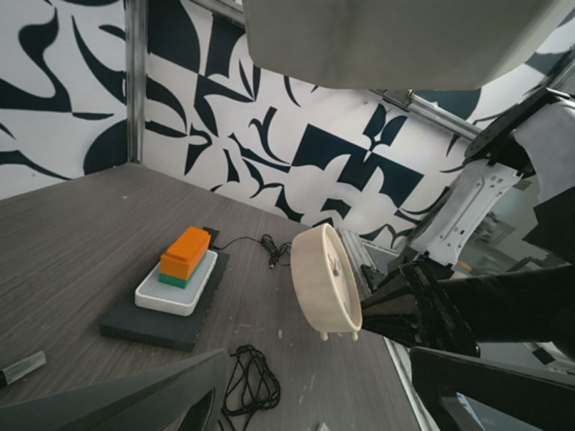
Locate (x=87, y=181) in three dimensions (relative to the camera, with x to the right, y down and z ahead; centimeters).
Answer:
(-44.6, -7.6, 41.1)

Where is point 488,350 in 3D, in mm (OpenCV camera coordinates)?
(485, 326, 443)

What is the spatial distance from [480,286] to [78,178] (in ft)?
2.305

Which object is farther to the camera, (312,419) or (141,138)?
(141,138)

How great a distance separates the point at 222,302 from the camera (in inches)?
11.72

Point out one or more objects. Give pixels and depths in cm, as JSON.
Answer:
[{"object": "black flat box", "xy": [140, 325], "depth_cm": 21.1}, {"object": "beige clock", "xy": [324, 270], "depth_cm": 16.2}, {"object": "white network switch", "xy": [148, 297], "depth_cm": 21.8}, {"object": "orange green block", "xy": [177, 281], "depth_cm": 23.5}]

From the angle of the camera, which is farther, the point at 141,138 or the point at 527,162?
the point at 141,138

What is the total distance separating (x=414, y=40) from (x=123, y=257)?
403mm

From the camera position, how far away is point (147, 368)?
0.204 metres

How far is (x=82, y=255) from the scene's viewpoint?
0.276m

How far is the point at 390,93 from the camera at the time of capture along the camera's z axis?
0.484 m

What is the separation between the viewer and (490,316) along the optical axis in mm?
162

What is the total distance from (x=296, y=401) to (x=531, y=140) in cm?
46.7

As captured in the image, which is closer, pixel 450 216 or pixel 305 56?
pixel 305 56

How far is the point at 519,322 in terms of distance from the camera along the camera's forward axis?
0.155m

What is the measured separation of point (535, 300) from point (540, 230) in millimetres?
65

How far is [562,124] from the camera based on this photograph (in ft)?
0.731

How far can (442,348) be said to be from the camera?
164 mm
